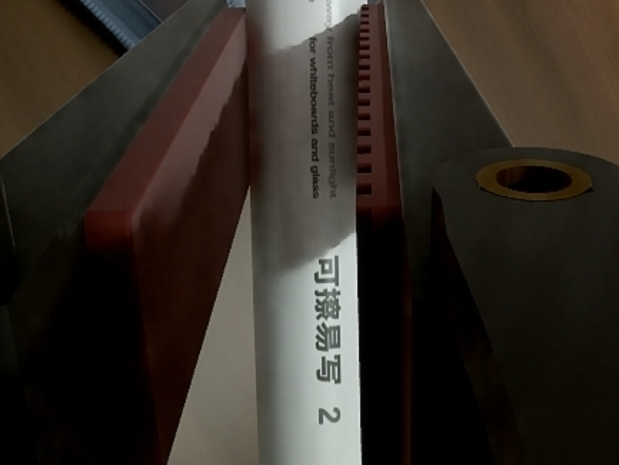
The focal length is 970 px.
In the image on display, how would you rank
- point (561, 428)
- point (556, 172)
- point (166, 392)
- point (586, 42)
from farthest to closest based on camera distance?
point (586, 42)
point (166, 392)
point (556, 172)
point (561, 428)

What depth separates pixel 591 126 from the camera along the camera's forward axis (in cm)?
33.3

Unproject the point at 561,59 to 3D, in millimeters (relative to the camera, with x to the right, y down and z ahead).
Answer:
(87, -60, 330)

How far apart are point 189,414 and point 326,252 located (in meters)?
0.151

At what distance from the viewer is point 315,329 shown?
0.402 feet

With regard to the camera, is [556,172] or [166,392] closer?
[556,172]

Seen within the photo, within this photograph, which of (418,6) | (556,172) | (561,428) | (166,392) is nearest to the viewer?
(561,428)

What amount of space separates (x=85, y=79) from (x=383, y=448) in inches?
8.21

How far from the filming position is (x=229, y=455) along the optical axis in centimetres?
26.5

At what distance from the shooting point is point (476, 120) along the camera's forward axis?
0.075m

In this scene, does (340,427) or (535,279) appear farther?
(340,427)

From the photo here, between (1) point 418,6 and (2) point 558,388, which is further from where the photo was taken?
(1) point 418,6

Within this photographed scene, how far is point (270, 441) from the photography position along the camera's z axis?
0.126 meters

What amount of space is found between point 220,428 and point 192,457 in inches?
0.42

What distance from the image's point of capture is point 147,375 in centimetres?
6.8

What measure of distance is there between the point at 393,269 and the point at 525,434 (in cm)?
3.4

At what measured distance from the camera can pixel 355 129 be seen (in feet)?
0.404

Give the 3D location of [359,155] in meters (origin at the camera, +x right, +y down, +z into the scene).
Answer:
(0.004, -0.006, 0.072)

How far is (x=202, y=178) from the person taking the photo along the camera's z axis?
0.091 m

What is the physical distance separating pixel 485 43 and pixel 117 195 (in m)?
0.267

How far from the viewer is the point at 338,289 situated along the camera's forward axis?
0.403ft

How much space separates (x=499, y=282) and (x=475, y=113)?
4.0cm

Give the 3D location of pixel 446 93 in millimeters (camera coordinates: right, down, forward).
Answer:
(12, -12, 83)
